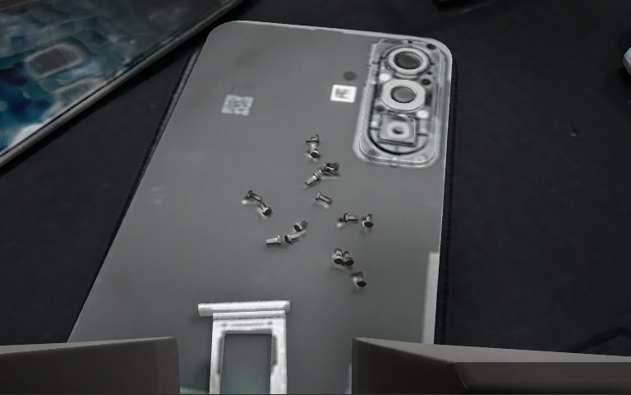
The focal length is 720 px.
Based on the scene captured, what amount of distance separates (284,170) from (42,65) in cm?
7.3

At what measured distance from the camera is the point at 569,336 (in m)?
0.151

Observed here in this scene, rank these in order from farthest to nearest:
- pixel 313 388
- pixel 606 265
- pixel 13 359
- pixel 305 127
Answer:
pixel 305 127 → pixel 606 265 → pixel 313 388 → pixel 13 359

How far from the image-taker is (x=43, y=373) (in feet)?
0.224

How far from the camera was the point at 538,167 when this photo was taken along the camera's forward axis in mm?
183

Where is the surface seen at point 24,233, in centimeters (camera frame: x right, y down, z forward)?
(-6.7, 0.8, 16.5)

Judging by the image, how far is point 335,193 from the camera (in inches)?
6.77

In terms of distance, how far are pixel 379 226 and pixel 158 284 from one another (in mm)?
51

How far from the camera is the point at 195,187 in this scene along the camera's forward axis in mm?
173

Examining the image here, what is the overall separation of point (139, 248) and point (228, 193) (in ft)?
0.081

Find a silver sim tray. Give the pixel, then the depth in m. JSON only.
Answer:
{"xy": [246, 314], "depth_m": 0.148}

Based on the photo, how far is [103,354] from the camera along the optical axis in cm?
8.4

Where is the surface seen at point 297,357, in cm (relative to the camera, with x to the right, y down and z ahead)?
(-0.4, 3.2, 14.4)

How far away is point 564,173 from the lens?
18.3 cm

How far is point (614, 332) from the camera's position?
0.498 feet

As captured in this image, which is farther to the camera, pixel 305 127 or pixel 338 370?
pixel 305 127

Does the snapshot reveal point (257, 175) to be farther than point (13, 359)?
Yes

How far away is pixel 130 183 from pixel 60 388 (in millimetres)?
110
